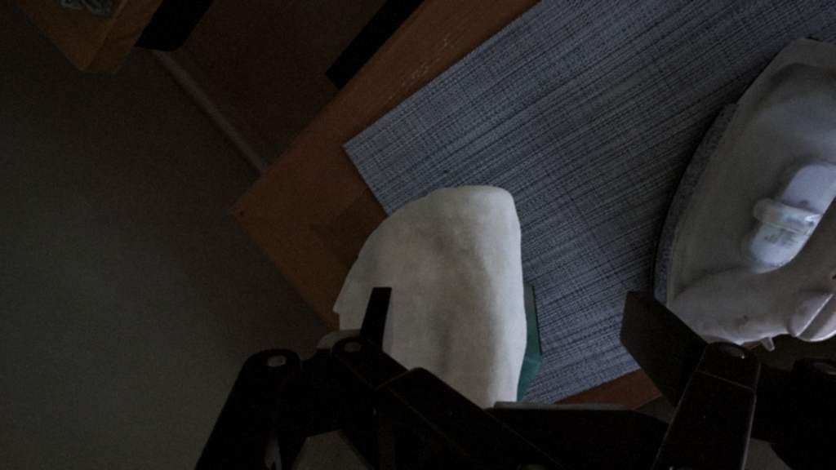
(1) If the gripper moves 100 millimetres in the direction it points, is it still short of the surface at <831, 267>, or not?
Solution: no
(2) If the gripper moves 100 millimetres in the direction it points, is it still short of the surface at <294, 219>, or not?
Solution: yes
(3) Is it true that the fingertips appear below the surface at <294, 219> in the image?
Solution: yes
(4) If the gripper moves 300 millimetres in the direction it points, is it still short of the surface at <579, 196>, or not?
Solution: no
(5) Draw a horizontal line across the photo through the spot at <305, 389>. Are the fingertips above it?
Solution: yes
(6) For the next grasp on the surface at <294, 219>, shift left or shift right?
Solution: left
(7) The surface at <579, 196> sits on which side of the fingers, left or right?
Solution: right
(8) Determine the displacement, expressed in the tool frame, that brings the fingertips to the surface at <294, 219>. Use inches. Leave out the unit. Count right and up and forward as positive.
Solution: -6.6, -1.8, +10.3
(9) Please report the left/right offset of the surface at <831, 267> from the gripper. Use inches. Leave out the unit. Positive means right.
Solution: +7.6
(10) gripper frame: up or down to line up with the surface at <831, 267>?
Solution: down
